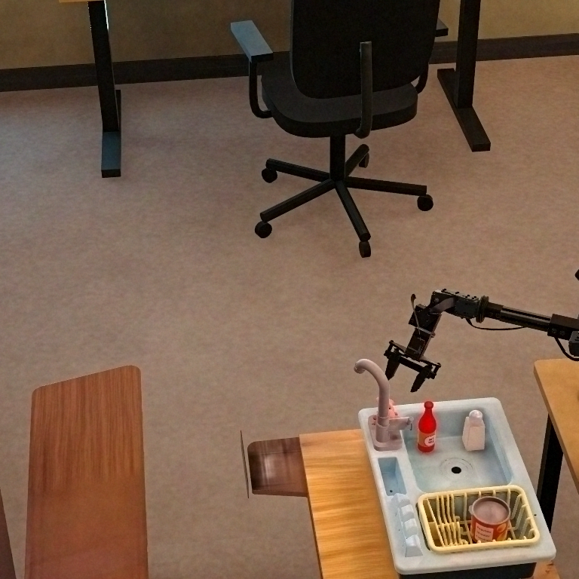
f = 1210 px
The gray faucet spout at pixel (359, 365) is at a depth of 2.1 m.
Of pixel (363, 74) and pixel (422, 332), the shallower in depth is pixel (422, 332).
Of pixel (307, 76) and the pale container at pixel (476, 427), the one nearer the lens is the pale container at pixel (476, 427).
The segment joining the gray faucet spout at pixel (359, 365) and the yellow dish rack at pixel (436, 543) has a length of 0.3 m.
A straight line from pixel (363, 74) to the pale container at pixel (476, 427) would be 1.7 m long.
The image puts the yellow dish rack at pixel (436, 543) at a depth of 2.0 m.
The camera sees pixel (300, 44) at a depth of 3.6 m.
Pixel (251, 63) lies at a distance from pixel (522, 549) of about 2.2 m.
